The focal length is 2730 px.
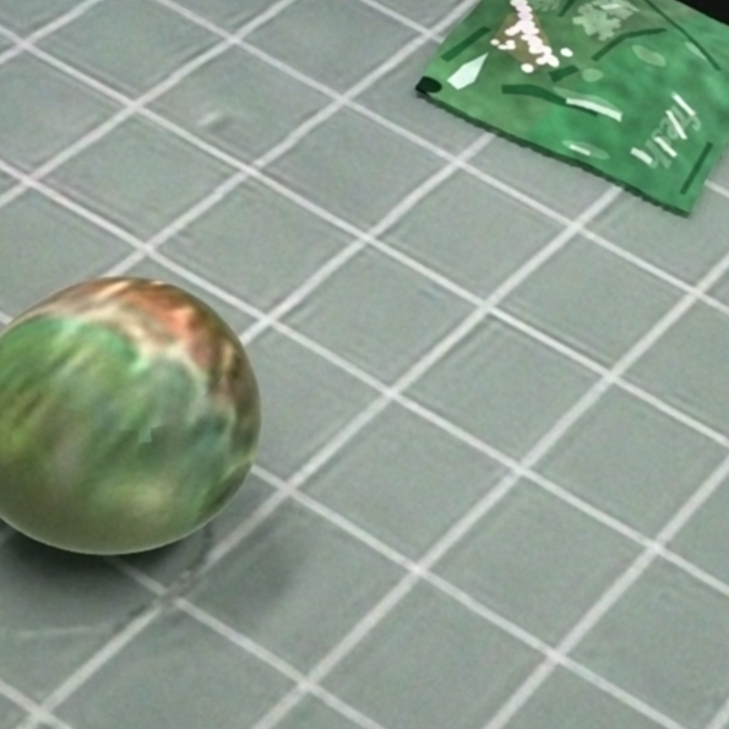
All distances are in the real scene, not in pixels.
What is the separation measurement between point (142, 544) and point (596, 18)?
0.931 ft

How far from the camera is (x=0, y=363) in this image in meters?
0.601

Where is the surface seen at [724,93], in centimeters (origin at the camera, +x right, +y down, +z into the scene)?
(10.8, -8.1, 81.7)

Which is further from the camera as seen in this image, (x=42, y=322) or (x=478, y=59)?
(x=478, y=59)

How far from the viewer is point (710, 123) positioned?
0.805m

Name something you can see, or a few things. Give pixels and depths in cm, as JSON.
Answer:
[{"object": "green packet", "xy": [604, 77], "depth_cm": 80.4}]

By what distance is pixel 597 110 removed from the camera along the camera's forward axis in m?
0.793

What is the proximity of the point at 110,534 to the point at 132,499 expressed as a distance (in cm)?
1.2

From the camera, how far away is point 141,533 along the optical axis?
1.991 feet

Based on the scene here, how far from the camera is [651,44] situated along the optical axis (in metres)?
0.823

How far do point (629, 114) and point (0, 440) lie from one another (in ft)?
0.881

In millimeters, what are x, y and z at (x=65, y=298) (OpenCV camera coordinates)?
(-67, -15, 609)

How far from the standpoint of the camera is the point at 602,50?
0.814 m

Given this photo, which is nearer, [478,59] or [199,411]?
[199,411]

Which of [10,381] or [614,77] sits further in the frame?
[614,77]

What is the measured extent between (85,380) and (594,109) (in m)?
0.251

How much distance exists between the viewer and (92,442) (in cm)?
59.1

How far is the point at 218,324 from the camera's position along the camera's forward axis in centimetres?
61.5
